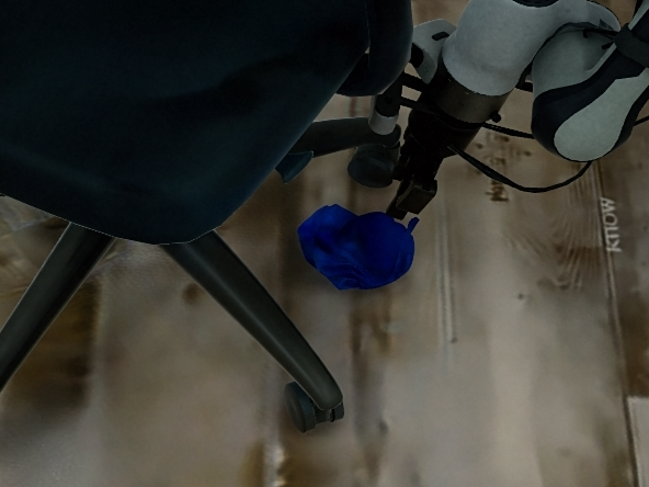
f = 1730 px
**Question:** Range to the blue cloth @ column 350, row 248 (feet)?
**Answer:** 6.7

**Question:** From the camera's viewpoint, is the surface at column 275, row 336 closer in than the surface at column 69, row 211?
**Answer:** Nope

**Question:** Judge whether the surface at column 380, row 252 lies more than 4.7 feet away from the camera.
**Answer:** Yep

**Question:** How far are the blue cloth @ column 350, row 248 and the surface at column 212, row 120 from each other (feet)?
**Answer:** 1.7

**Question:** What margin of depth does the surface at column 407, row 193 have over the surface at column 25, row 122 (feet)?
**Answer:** 1.1

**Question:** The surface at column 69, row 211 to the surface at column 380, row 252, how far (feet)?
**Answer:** 1.9

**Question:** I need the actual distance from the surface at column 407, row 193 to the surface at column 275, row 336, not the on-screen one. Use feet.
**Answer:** 0.7

